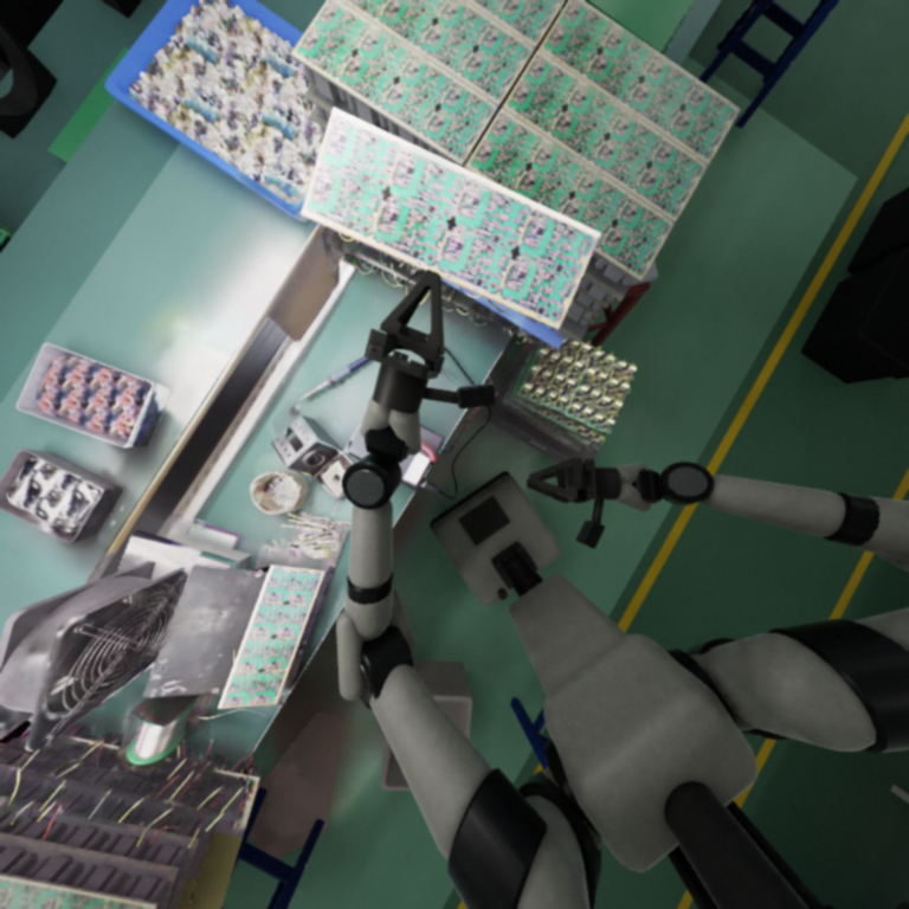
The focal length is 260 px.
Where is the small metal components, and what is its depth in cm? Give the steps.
Position in the image: (72, 498)
Edge pixels: (17, 477), (88, 513)
Size in the image = √((88 - 17)² + (513 - 477)²) = 80 px
Actual size ≈ 13.4 cm
Distance = focal length × actual size / size in the image = 260 × 13.4 / 80 = 43.5 cm
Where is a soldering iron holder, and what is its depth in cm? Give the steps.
Position in the image: (313, 442)
Edge pixels: (302, 473), (334, 442)
Size in the image = √((334 - 302)² + (473 - 442)²) = 45 px
Actual size ≈ 9.4 cm
Distance = focal length × actual size / size in the image = 260 × 9.4 / 45 = 54.3 cm
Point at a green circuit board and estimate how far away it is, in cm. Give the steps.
Position in the image: (547, 253)
Edge pixels: (316, 160), (581, 278)
Size in the image = √((581 - 316)² + (278 - 160)²) = 290 px
Actual size ≈ 29.0 cm
Distance = focal length × actual size / size in the image = 260 × 29.0 / 290 = 26.0 cm
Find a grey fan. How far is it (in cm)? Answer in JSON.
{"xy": [60, 662], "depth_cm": 34.9}
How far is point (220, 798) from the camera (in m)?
0.529
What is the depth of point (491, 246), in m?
0.271
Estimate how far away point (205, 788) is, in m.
0.549
